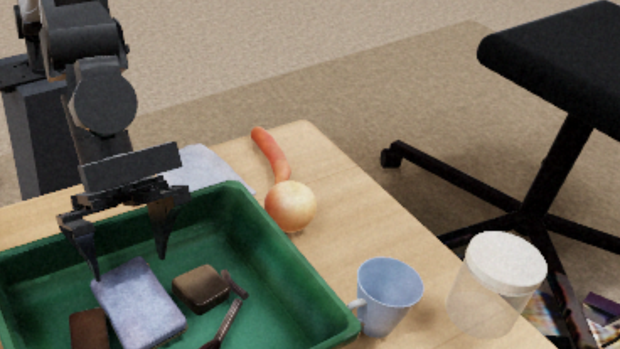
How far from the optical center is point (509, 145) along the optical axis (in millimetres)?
1952

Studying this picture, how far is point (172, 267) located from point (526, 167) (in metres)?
1.370

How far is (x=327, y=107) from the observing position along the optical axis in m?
1.976

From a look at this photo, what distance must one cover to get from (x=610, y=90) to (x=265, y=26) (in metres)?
1.401

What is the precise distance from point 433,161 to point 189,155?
2.866 feet

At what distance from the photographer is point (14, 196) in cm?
144.4

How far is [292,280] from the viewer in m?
0.722

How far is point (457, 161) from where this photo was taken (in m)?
1.849

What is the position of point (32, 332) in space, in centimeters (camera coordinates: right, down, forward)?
(-30.3, 17.3, 64.4)

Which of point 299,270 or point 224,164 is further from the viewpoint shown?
point 224,164

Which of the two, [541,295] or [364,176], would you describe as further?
[541,295]

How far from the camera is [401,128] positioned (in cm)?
193.9

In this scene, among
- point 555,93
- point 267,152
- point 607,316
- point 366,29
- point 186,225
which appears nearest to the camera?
point 186,225

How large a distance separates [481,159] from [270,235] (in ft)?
4.083

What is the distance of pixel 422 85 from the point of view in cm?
217.0

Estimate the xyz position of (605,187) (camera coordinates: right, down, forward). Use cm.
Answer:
(81.2, 4.1, 185.3)

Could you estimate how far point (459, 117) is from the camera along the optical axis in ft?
6.696
